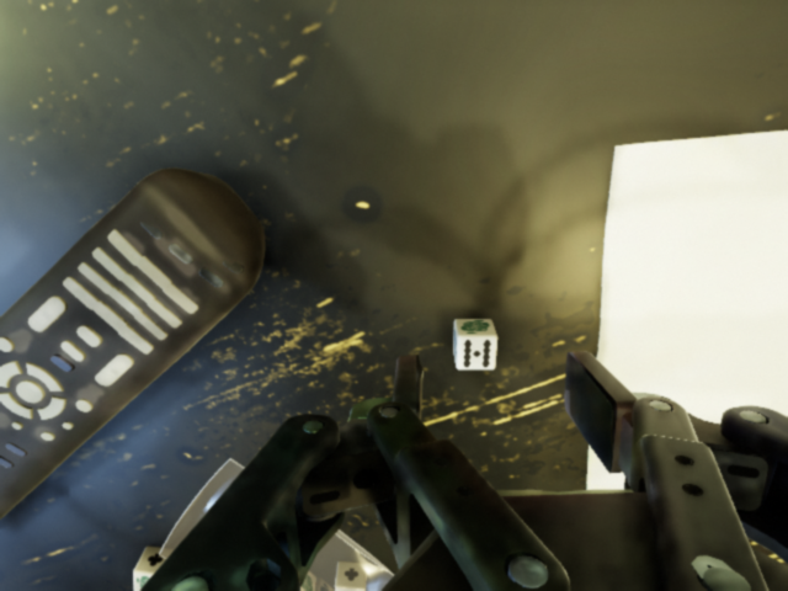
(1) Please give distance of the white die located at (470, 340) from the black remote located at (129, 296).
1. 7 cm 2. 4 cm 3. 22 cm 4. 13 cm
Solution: 4
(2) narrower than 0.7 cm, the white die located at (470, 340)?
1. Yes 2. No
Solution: 2
